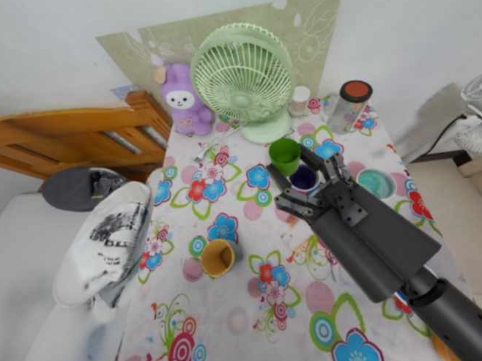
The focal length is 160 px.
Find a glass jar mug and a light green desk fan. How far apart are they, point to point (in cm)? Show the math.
Glass jar mug: pixel (341, 111), depth ≈ 44.8 cm
Light green desk fan: pixel (266, 121), depth ≈ 56.2 cm
Difference across the image ≈ 19.5 cm
Depth difference = 56.2 - 44.8 = 11.4 cm
Distance = sqrt(difference across the image^2 + depth difference^2) = sqrt(19.5^2 + 11.4^2) = 22.6 cm
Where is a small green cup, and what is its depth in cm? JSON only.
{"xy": [291, 151], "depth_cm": 31.1}
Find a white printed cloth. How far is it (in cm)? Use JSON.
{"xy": [124, 216], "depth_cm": 63.2}
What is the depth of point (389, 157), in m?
0.469
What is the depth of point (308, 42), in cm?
44.8
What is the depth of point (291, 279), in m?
0.374
